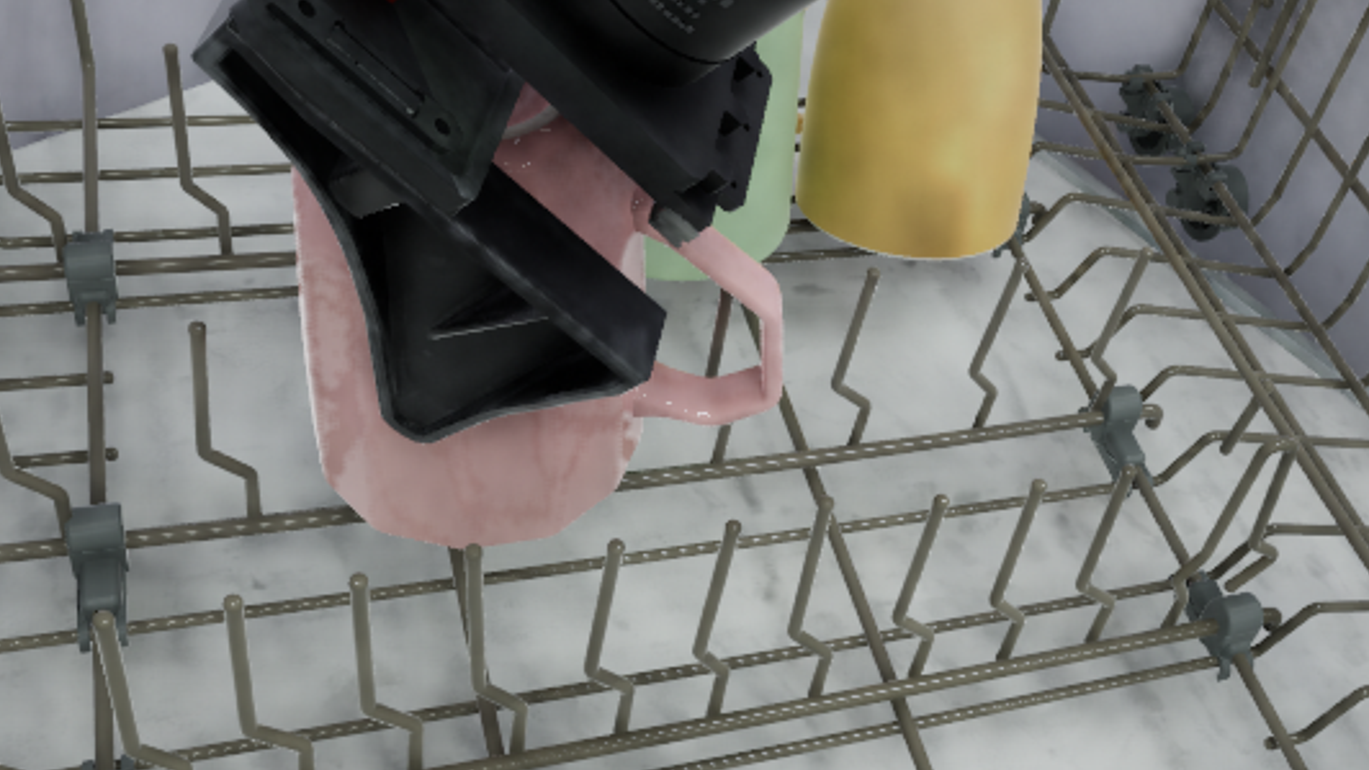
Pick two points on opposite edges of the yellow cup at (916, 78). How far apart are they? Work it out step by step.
True size ≈ 7.6 cm
Endpoints: (813, 61), (1036, 98)
Size in the image = √((1036 − 813)² + (98 − 61)²) = 226 px
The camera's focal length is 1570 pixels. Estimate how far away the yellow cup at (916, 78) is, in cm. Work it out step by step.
Distance from the camera = focal length × true size ÷ size in the image = 1570 × 7.6 ÷ 226 = 52.8 cm
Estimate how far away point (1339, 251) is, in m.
0.669
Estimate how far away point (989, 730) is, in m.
0.479
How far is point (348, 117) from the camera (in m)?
0.268
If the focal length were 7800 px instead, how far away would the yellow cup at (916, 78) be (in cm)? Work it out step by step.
Distance from the camera = focal length × true size ÷ size in the image = 7800 × 7.6 ÷ 226 = 262.3 cm
